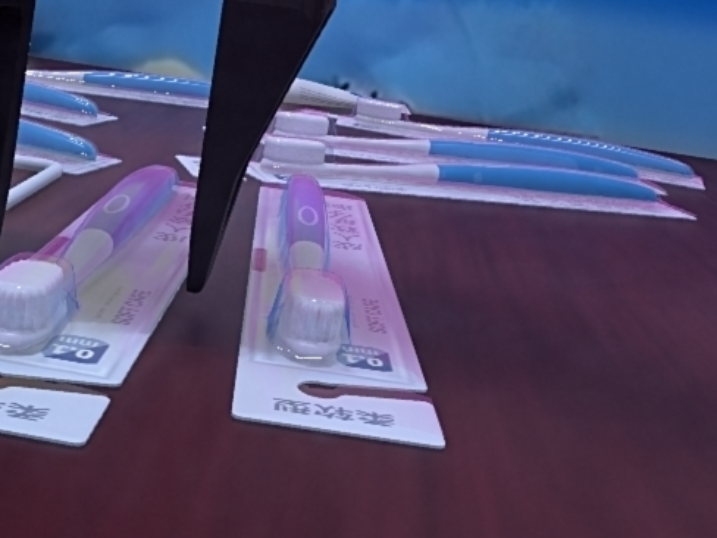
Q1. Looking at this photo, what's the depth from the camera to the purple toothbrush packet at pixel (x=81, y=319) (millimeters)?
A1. About 233 mm.

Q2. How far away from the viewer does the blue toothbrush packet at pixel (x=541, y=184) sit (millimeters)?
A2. About 494 mm.

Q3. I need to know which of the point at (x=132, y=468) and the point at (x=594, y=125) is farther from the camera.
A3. The point at (x=594, y=125).

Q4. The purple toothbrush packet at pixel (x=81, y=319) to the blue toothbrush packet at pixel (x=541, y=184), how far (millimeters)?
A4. About 299 mm.

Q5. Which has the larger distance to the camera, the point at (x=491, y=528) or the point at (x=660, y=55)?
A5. The point at (x=660, y=55).

